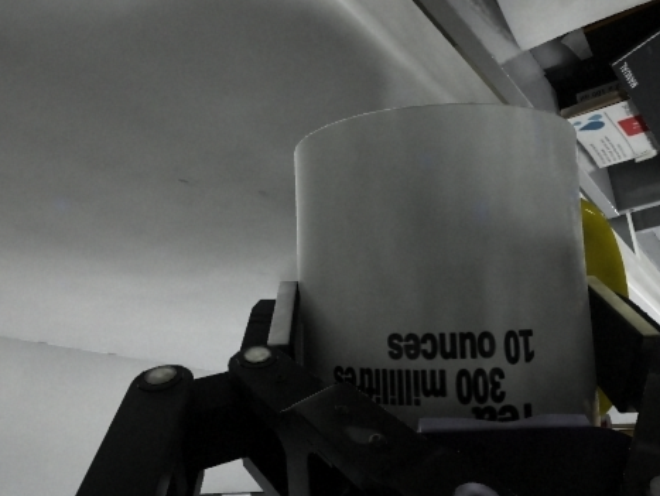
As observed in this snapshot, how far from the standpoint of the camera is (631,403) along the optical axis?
12.4 centimetres

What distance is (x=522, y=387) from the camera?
0.11 meters

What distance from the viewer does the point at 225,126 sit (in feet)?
0.75

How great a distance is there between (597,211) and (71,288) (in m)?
0.40

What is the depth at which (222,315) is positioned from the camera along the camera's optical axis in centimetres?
51.0

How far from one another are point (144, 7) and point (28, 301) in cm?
38.5

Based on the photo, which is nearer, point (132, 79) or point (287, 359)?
point (287, 359)

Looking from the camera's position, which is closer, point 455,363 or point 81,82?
point 455,363

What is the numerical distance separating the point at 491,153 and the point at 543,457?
0.209 ft

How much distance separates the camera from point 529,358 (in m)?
0.11

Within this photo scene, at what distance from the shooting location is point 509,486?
0.253 ft

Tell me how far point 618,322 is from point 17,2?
0.20 meters

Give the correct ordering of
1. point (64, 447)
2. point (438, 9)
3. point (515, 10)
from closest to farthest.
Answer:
point (438, 9), point (515, 10), point (64, 447)

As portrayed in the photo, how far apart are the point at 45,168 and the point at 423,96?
187 mm

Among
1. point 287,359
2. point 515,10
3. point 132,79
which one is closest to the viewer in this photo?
point 287,359

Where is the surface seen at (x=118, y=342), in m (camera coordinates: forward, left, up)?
(0.622, 0.243, -0.109)

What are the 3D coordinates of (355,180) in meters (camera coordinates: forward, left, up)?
(0.123, -0.006, 0.016)

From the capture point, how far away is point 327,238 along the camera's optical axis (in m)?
0.13

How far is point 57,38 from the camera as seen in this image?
18.5 cm

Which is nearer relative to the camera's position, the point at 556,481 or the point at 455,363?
the point at 556,481

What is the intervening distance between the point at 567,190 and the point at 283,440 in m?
0.09

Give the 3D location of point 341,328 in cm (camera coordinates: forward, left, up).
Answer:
(12.4, -0.3, -1.9)

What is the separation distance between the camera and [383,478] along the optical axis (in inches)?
2.90
